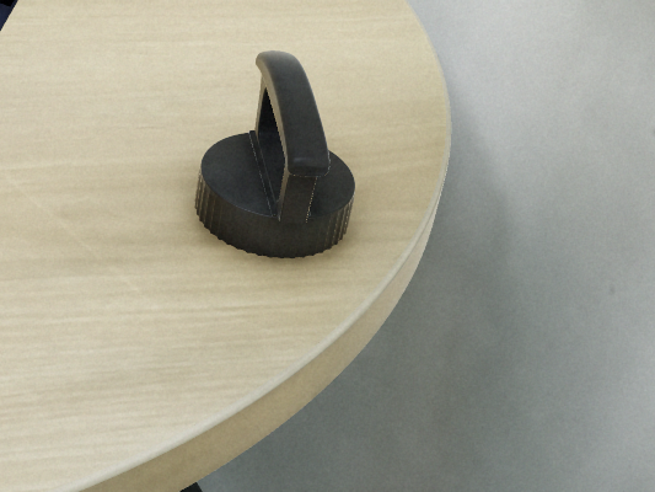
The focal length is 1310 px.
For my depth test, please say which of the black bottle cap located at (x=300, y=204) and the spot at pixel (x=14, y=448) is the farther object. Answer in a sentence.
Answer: As for the black bottle cap located at (x=300, y=204) and the spot at pixel (x=14, y=448), the farther away is the black bottle cap located at (x=300, y=204).
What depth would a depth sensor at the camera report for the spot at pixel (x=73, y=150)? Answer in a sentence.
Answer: The distance between the lens and the spot at pixel (x=73, y=150) is 59.6 centimeters.
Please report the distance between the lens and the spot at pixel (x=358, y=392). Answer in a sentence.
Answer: The spot at pixel (x=358, y=392) appears at a camera distance of 100.6 centimeters.
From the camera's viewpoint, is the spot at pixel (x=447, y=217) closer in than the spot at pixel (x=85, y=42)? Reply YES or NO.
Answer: NO
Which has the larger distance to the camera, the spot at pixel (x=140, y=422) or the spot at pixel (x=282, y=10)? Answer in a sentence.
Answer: Comparing how far the spot at pixel (x=140, y=422) and the spot at pixel (x=282, y=10) are from the camera, the farther is the spot at pixel (x=282, y=10).
